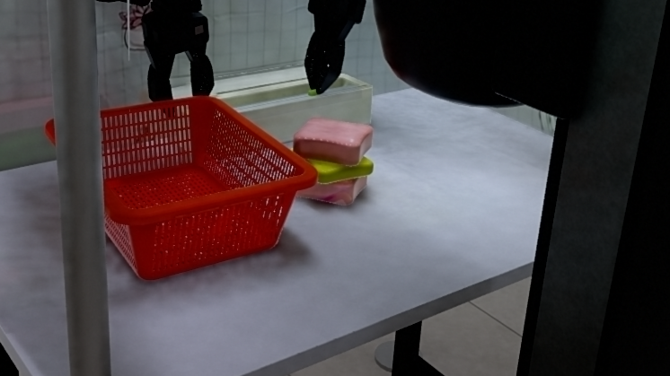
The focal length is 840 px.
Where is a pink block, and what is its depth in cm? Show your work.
Position in the image: (318, 144)
Edge pixels: (293, 135), (370, 147)
Size in the image = √((370 − 293)² + (147 − 135)²) = 78 px
Real size ≈ 11.5 cm
Distance from the camera = focal length × real size / size in the image = 840 × 11.5 / 78 = 123.8 cm
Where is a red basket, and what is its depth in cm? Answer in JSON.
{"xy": [132, 237], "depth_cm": 91.8}
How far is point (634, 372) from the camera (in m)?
0.755
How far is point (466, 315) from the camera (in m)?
2.273
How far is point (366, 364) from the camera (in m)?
2.041
